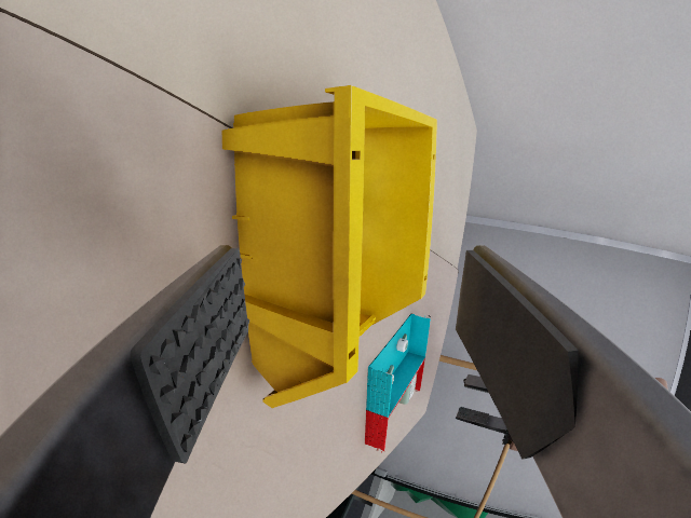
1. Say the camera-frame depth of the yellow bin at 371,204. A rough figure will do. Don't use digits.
Twenty-three centimetres
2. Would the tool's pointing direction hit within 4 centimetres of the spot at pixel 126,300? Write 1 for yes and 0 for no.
0
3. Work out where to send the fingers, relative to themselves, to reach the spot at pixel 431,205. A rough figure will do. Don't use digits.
Five centimetres to the right, zero centimetres up, thirteen centimetres forward
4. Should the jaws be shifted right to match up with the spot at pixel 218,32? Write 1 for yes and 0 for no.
0
